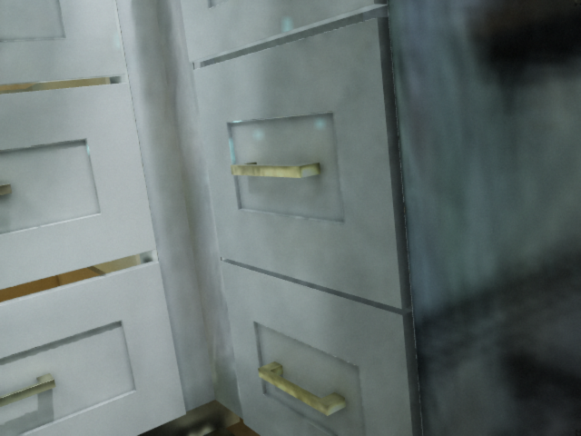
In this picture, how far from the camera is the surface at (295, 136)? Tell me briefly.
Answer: Estimated at 25.5 inches.
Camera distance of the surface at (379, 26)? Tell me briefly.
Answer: It's 19.9 inches away.
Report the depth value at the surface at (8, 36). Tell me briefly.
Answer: Depth: 30.1 inches.
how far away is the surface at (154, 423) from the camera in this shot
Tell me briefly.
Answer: Close to 36.5 inches.
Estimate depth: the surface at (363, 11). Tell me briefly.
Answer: Its depth is about 21.0 inches.
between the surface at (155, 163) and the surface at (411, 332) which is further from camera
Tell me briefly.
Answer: The surface at (155, 163) is the more distant one.
